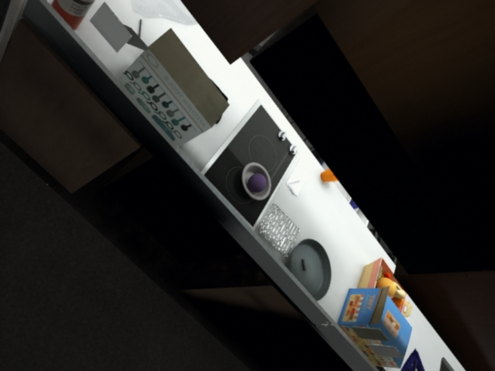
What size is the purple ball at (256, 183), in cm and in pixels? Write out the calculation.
Physical size ≈ 7.1 cm
Opposite edges: (256, 173), (256, 192)
Size in pixels = 192 - 173 = 19 px
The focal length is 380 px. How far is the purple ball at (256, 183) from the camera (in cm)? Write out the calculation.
Depth = focal length · physical size / size in pixels = 380 · 7.1 / 19 = 142.0 cm
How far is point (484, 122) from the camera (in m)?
0.691
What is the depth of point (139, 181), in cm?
162.5
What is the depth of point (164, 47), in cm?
107.3
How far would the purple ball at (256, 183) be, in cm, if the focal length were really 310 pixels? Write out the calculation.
Depth = focal length · physical size / size in pixels = 310 · 7.1 / 19 = 115.8 cm
